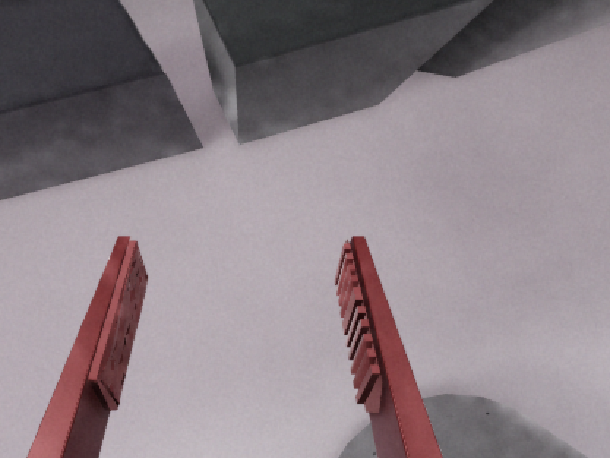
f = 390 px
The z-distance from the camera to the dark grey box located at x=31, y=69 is 14.5 inches.
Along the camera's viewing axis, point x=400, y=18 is 17.2 inches out.
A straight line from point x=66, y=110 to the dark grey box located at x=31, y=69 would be 2.2 inches long.
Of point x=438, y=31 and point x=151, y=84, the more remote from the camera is point x=438, y=31.
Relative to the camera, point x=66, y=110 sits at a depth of 16.2 inches.
